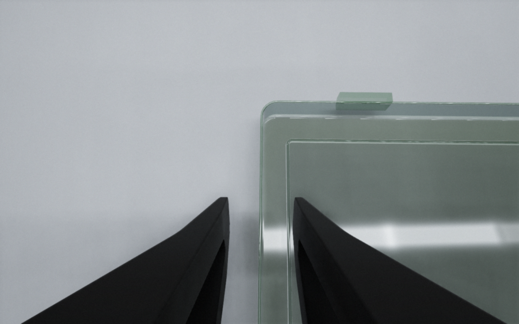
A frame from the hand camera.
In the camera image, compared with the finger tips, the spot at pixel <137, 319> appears lower.
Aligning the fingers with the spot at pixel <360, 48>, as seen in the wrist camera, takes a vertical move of 5 cm up.
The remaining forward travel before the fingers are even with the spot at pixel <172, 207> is 2 cm.
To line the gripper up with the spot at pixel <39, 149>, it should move 10 cm left and 1 cm up.
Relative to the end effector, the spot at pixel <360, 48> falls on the right.
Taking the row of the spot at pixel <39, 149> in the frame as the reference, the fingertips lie below it.
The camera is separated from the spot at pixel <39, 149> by 13 cm.
